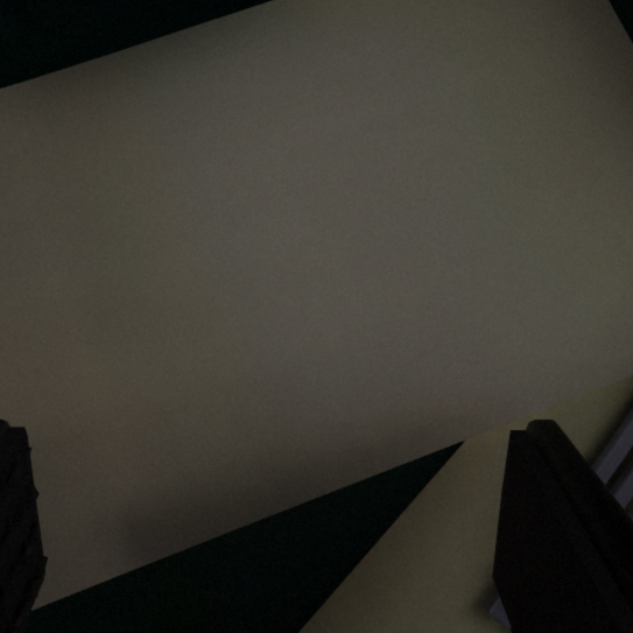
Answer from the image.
[request] Could you estimate how far the point at (56,41) is from the fingertips of the gripper?
[1] 133 millimeters
[2] 190 millimeters
[reply] [1] 133 millimeters
[request] Along the line the hand is pointing, how far ahead of the fingertips does the point at (209,569) lie?
[1] 78 millimeters
[2] 234 millimeters
[3] 45 millimeters
[4] 135 millimeters
[reply] [3] 45 millimeters
[request] how far till the fingertips are even with the point at (457,252)
[1] 274 millimeters
[2] 44 millimeters
[3] 80 millimeters
[4] 148 millimeters
[reply] [3] 80 millimeters
[request] Determine the left-right offset of the point at (457,252) from the fingertips.
[1] left: 43 millimeters
[2] right: 43 millimeters
[reply] [2] right: 43 millimeters
